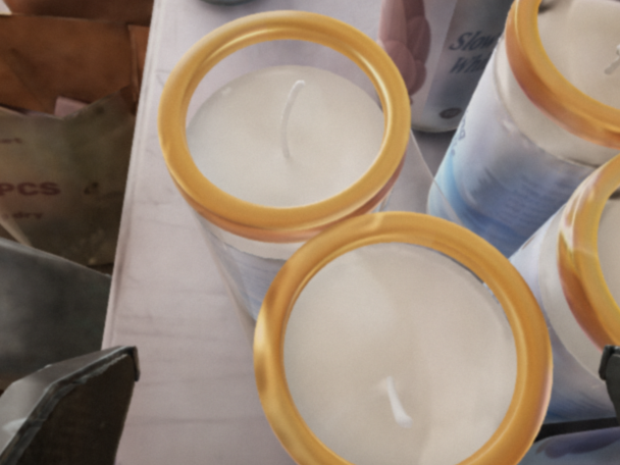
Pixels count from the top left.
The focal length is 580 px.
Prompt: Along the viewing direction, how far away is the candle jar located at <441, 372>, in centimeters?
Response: about 15.4 centimeters

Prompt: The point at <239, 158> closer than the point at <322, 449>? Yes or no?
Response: no

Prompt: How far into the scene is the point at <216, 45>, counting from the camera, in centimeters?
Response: about 16.3 centimeters

